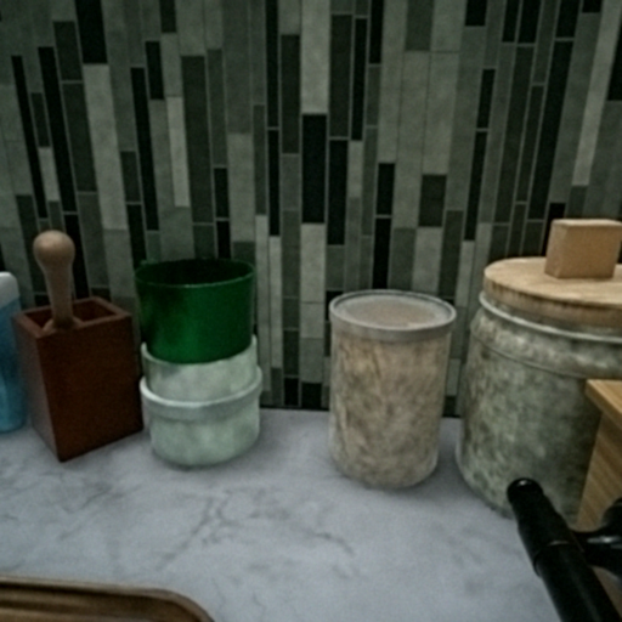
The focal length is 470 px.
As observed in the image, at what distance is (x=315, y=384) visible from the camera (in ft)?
1.685

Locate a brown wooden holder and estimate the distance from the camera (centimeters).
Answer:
(96, 382), 43.2 centimeters

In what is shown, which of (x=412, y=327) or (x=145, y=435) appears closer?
(x=412, y=327)

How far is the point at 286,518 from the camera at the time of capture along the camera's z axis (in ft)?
1.209

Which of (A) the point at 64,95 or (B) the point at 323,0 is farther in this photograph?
(A) the point at 64,95

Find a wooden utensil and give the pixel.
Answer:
(54,253)

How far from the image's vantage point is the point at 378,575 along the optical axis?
0.319m

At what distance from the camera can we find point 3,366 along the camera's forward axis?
1.495 ft

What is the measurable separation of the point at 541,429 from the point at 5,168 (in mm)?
533

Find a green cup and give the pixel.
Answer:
(203, 306)

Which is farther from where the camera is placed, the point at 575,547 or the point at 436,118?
the point at 436,118

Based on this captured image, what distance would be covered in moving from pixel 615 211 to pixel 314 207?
278 mm

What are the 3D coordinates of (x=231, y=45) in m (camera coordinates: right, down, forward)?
(-0.070, -0.234, 0.415)

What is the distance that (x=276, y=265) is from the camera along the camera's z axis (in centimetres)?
47.5

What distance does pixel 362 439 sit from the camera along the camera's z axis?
1.285 feet

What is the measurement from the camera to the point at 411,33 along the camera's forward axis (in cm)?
40.1

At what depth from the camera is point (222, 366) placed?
0.405m

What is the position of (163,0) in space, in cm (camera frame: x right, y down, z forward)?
(-12.8, -26.9, 40.9)

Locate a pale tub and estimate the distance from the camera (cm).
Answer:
[203, 430], 41.6 cm

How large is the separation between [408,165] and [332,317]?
163 mm

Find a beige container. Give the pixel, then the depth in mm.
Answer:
[391, 450], 388 mm

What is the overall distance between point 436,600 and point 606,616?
0.481 ft

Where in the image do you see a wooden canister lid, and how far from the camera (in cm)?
[592,297], 31.3 cm
